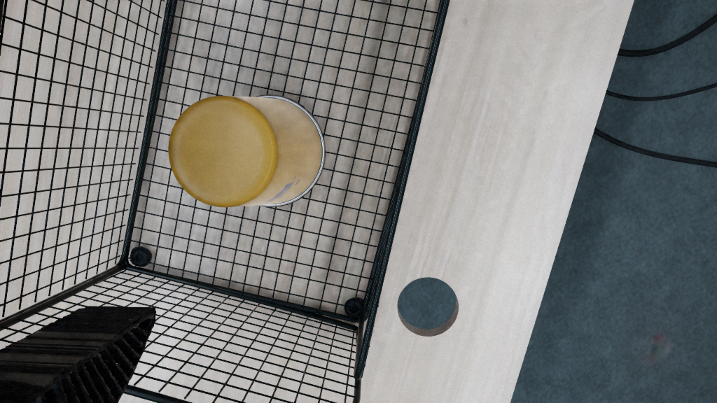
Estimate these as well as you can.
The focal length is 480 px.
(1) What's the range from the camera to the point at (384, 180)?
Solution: 37.2 centimetres
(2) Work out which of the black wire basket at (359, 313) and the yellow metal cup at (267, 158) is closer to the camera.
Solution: the yellow metal cup
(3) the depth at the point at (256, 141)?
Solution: 26.0 centimetres
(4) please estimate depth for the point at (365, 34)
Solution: 36.1 centimetres
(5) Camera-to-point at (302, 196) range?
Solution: 37.2 centimetres
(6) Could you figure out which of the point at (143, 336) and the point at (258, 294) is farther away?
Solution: the point at (258, 294)
